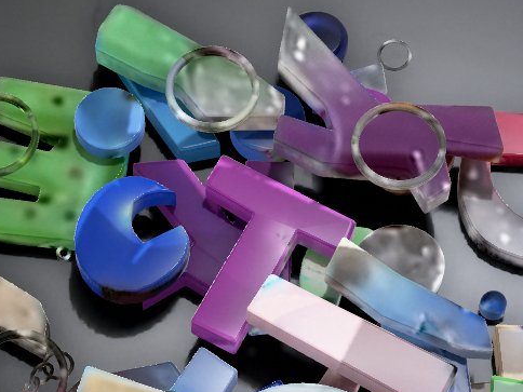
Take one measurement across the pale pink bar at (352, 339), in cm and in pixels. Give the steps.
Physical size ≈ 1.5 cm
Edge pixels: (337, 372), (363, 319)
Apparent size = sqrt((363 - 337)^2 + (372 - 319)^2) = 59 px
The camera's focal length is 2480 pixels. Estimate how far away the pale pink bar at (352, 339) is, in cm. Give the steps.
Distance = focal length * physical size / apparent size = 2480 * 1.5 / 59 = 63.1 cm
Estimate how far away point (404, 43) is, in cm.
68.2
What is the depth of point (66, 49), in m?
0.69
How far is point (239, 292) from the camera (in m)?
0.64
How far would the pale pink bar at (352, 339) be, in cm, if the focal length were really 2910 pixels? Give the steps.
Distance = focal length * physical size / apparent size = 2910 * 1.5 / 59 = 74.0 cm
